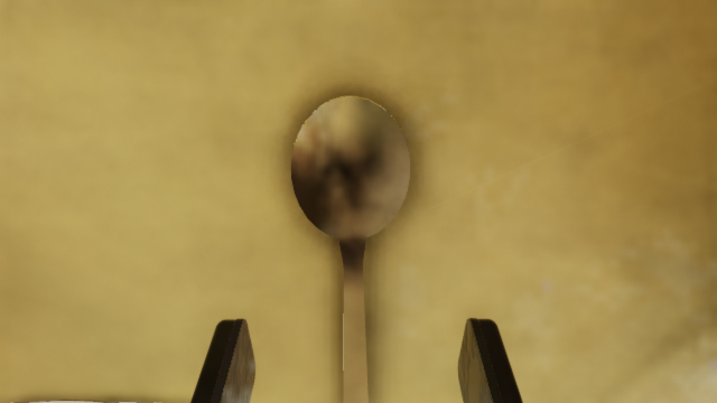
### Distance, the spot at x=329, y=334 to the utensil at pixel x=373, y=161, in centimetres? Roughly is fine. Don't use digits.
Seven centimetres.

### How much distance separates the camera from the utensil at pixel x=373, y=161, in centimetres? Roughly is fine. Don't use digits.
Thirteen centimetres.

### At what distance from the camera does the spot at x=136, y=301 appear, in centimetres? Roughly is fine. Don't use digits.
Fifteen centimetres.

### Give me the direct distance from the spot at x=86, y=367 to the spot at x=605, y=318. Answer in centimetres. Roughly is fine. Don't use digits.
Nineteen centimetres.

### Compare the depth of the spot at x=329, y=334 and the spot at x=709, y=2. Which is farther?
The spot at x=329, y=334.

